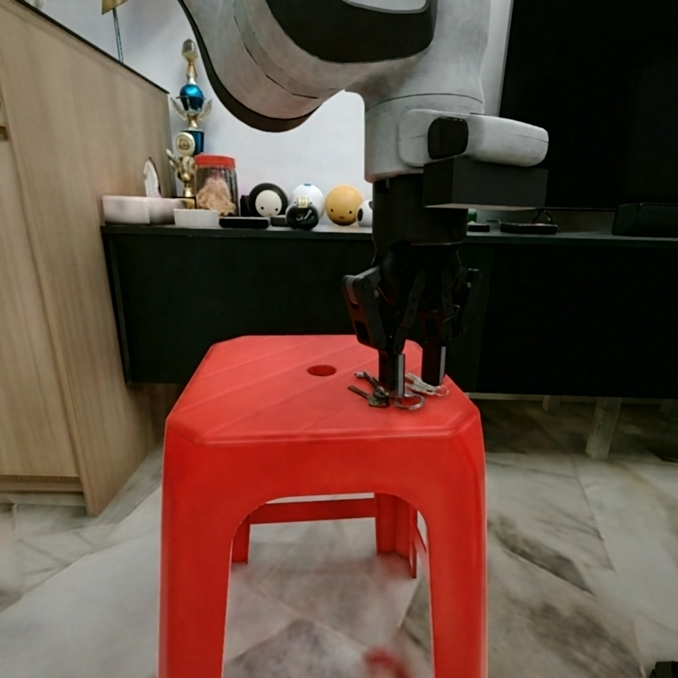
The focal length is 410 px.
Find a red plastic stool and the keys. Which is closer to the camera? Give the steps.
Red plastic stool: pixel (213, 450), depth ≈ 30.9 cm
Keys: pixel (376, 400), depth ≈ 37.5 cm
Comparison: 30.9 < 37.5
Answer: red plastic stool
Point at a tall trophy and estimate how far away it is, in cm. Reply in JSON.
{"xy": [190, 96], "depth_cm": 108.7}
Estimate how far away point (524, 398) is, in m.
1.41
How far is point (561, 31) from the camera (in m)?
0.94
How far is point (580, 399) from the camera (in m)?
1.41
